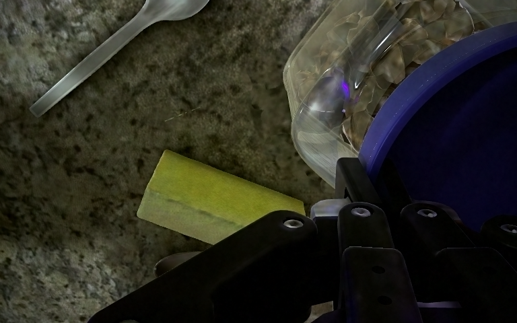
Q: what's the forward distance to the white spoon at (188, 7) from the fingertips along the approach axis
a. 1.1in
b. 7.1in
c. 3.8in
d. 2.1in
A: b.
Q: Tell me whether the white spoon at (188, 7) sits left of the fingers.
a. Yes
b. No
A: a.
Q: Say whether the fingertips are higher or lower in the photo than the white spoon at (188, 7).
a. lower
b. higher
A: a.
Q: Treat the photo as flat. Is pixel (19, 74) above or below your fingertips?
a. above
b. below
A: a.
